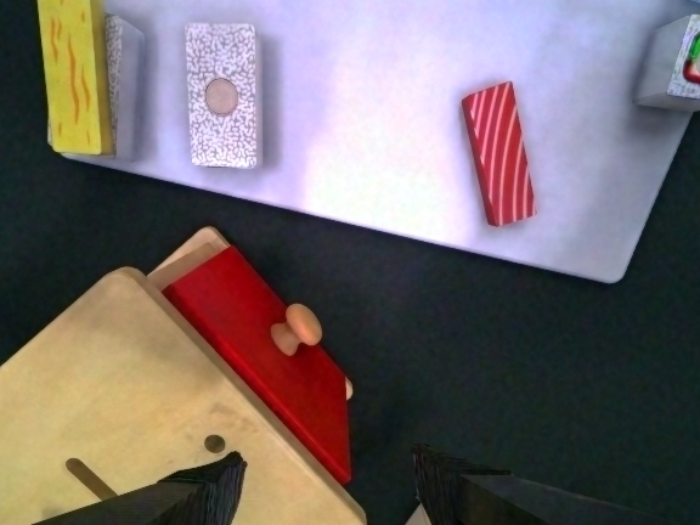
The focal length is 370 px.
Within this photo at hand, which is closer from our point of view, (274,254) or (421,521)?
(274,254)

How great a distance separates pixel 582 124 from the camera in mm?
222

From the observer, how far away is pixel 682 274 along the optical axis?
253mm

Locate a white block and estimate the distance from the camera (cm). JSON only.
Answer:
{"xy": [231, 86], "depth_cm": 18.7}

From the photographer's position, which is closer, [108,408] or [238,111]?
[108,408]

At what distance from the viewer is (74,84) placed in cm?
17.2

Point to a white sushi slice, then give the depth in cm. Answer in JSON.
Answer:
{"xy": [683, 51], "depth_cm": 19.4}

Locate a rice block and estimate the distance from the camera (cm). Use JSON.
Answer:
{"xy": [128, 39], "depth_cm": 18.4}

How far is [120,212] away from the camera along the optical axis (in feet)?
0.74

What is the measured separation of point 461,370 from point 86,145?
0.26 m

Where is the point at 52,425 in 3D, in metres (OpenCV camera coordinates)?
(-0.117, 0.064, 0.137)

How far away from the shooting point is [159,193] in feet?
0.74

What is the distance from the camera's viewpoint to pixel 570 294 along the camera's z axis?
9.95 inches

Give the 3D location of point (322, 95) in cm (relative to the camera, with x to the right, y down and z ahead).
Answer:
(-1.6, -9.6, 21.1)

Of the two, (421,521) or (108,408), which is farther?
(421,521)

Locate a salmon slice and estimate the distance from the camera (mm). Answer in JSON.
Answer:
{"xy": [507, 168], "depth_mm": 213}

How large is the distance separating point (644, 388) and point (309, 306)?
23.8 cm

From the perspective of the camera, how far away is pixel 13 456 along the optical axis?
0.14 m

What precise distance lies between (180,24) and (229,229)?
11.7cm

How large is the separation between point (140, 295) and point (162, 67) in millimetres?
148

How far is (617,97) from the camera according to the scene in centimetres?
22.0
